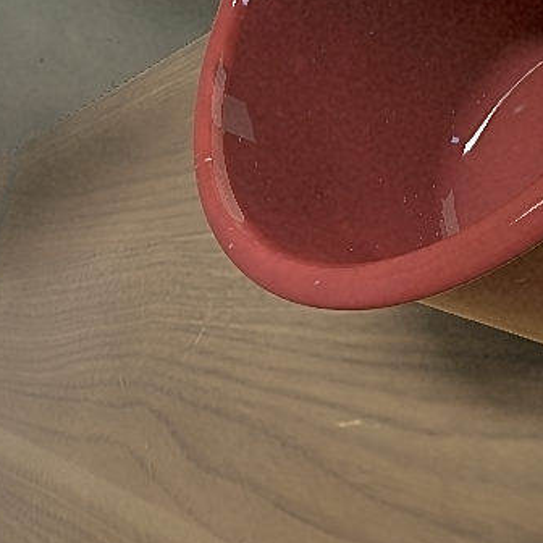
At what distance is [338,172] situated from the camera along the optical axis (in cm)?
13.4

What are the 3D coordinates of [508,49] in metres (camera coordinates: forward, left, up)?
(0.151, -0.059, 0.056)

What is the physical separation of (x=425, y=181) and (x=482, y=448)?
6.4 centimetres

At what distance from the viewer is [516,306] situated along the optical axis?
8.9 cm

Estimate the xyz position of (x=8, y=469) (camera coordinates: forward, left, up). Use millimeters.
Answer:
(355, 148, -111)

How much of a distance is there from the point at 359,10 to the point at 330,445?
11.6 cm

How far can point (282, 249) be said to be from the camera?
90 mm

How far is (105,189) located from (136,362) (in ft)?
0.392

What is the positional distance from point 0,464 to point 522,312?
35.2 cm

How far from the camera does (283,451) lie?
192 millimetres

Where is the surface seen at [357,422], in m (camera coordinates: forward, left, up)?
(0.173, -0.024, -0.041)

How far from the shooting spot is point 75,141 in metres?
0.410

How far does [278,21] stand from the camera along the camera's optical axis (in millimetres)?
122

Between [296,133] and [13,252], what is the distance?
1.241ft

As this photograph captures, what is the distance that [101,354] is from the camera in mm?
302

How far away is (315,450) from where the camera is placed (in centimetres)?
18.2

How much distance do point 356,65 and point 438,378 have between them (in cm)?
7.9

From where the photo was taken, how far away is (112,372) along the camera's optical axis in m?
0.289
